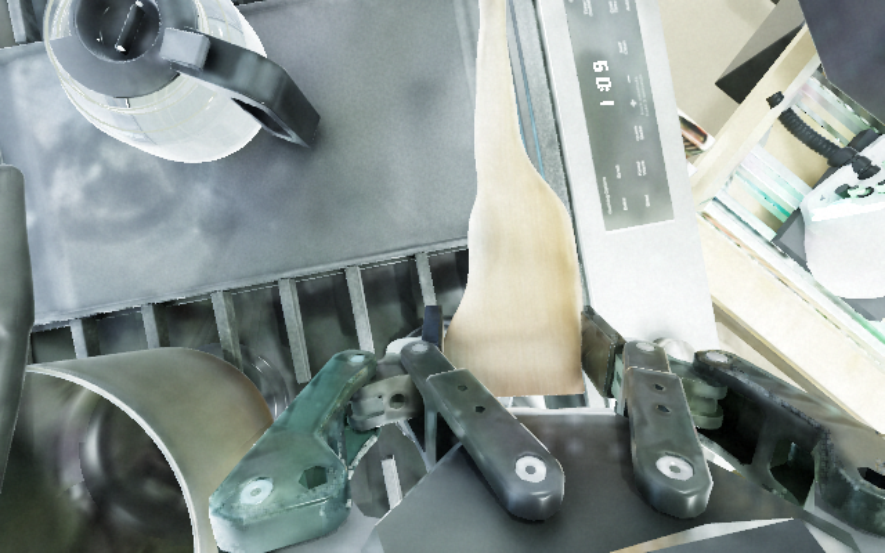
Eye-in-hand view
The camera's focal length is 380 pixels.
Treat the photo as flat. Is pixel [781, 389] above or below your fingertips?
Pixel [781, 389] appears below the fingertips in the photo.
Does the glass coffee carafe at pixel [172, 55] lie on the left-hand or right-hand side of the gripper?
The glass coffee carafe at pixel [172, 55] is positioned to the gripper's left.
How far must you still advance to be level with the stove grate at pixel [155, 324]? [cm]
Looking down the gripper's axis, the fingertips are behind the stove grate at pixel [155, 324] by 14.3 centimeters.
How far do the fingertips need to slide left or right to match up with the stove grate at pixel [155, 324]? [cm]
To be in line with the stove grate at pixel [155, 324], the fingertips should slide 26.6 centimeters left.
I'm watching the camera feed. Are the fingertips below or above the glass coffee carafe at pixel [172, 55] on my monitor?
The fingertips appear below the glass coffee carafe at pixel [172, 55] in the frame.
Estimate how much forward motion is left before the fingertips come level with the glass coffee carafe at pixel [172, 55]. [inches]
The approach depth from the fingertips to the glass coffee carafe at pixel [172, 55] is about 4.0 inches.
